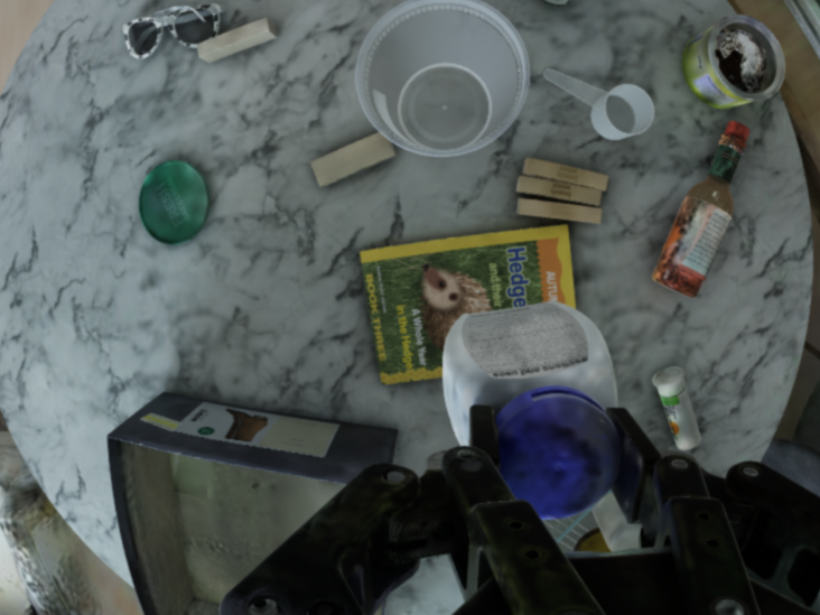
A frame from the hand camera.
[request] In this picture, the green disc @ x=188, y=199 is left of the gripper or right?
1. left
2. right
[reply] 1
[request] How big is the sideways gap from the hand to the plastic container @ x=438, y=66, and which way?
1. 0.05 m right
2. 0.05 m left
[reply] 2
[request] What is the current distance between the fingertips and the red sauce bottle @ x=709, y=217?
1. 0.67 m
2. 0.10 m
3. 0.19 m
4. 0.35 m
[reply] 4
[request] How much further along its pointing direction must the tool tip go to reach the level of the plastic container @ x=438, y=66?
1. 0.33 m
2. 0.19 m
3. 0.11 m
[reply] 1
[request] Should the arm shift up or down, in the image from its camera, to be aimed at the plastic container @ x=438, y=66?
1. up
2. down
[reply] 1
